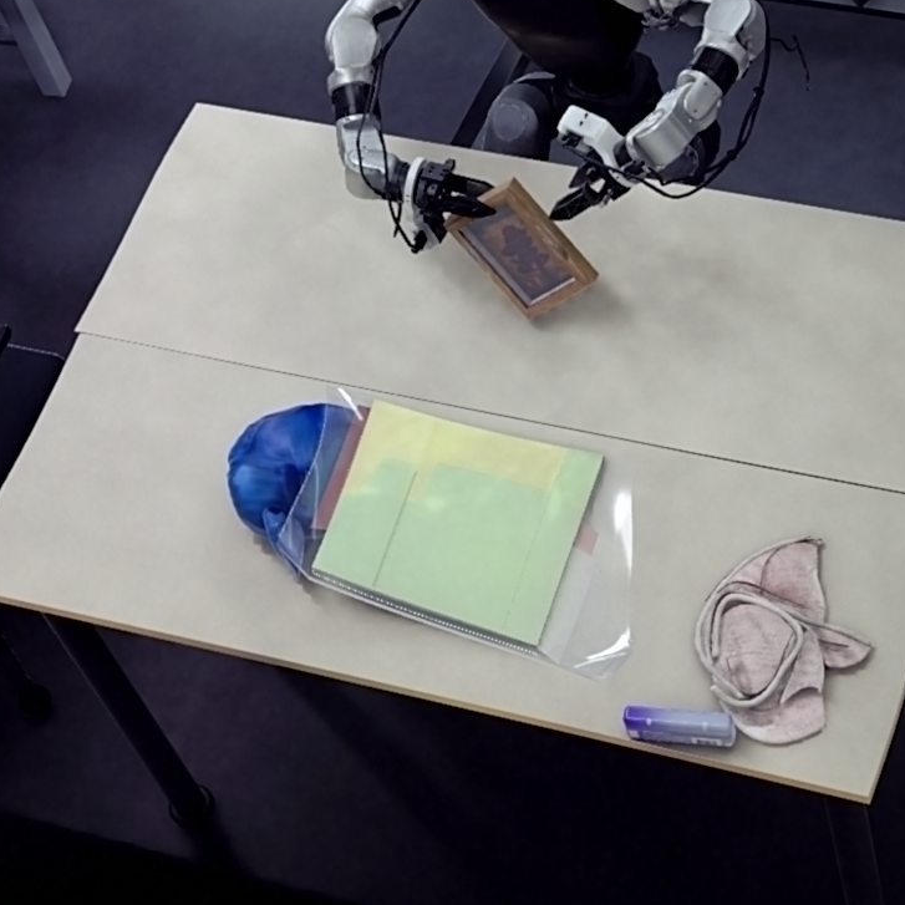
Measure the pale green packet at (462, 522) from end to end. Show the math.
True size ~ 41.7 cm
Opposite edges: (308, 474), (631, 576)
Size in pixels = sqrt((631 - 308)**2 + (576 - 474)**2) = 339 px
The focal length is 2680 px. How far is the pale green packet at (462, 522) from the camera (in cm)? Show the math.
Distance = focal length * true size / size in pixels = 2680 * 41.7 / 339 = 329.7 cm
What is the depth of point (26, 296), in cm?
465.5
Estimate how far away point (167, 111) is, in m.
4.841
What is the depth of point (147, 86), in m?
4.883
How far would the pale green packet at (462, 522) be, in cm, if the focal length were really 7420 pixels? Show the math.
Distance = focal length * true size / size in pixels = 7420 * 41.7 / 339 = 912.7 cm
